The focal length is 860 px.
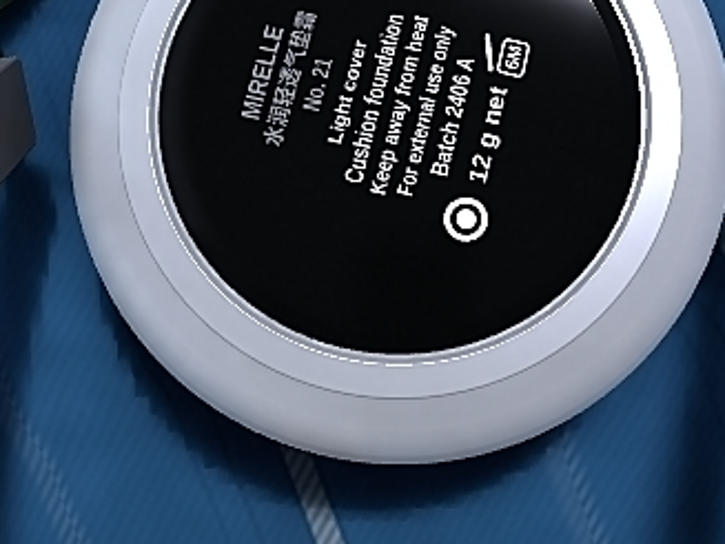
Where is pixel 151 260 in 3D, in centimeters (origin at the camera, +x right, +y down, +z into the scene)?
(-2.2, -0.1, 8.8)

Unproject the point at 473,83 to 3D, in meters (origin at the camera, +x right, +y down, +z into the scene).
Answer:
(0.011, -0.019, 0.086)

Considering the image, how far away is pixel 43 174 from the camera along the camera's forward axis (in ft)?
0.382

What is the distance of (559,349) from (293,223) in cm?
3.0

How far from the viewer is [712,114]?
0.281ft

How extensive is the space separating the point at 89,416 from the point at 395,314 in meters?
0.054

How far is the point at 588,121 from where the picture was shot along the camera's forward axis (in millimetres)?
85

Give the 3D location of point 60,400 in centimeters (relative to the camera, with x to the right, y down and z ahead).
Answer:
(-4.2, 1.8, 11.6)

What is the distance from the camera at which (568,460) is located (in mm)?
111

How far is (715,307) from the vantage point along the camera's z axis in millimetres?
111

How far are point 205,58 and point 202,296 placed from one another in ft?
0.081

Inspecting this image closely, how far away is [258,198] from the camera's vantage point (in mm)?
87

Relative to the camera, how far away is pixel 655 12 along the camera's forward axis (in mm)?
85

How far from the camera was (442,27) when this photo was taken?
0.086 m

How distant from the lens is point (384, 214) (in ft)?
0.282

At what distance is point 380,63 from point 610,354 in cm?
3.8
